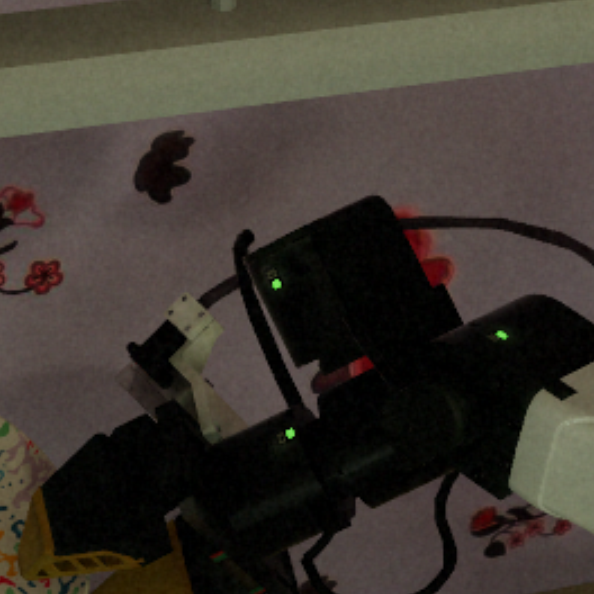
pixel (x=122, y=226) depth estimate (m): 2.09
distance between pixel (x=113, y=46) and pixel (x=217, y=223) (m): 1.31
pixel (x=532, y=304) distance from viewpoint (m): 1.66
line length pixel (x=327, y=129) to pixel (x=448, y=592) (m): 0.33
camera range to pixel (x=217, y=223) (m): 2.12
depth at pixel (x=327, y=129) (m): 2.12
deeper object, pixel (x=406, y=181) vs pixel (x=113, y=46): pixel (x=406, y=181)
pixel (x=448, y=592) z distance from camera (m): 2.30
